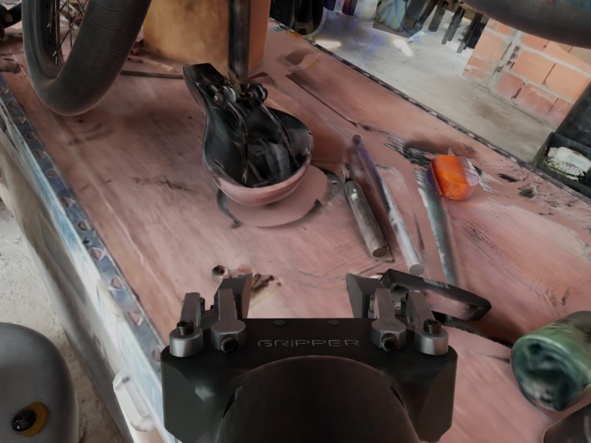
Guess how far the spot at pixel [543, 357] is from the lens. Answer in a sentence.

In this image, the depth of the spot at pixel [543, 357] is roughly 31.0 centimeters.

Find how much deeper the black tire at [87, 86] is than the spot at pixel [512, 15] in this image. Answer in a sentence.

From the viewpoint, the black tire at [87, 86] is farther than the spot at pixel [512, 15] by approximately 22.3 centimeters.

Which is the more faraway one, the spot at pixel [242, 43] or the spot at pixel [276, 319]? Answer in a sentence.

Depth comparison of the spot at pixel [242, 43] and the spot at pixel [276, 319]: the farther is the spot at pixel [242, 43].

